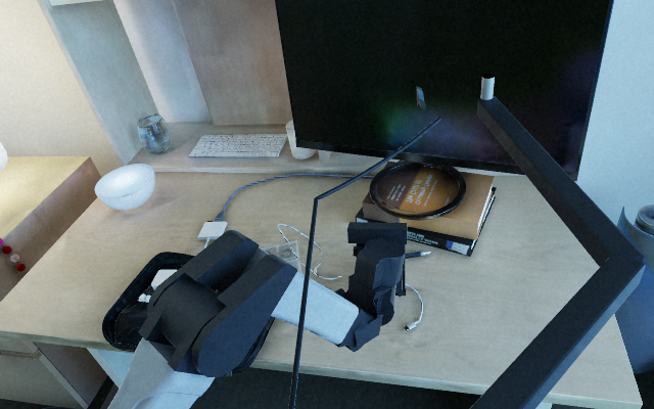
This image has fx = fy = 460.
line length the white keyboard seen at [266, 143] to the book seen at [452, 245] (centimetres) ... 63.8
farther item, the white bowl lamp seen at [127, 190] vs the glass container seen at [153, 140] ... glass container
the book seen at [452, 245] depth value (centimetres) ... 92.0
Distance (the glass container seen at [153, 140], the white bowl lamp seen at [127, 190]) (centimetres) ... 23.1
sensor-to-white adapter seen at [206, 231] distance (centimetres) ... 108.2
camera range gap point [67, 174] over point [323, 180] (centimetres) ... 29.2
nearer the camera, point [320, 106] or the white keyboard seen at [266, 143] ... point [320, 106]
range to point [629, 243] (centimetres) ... 35.0
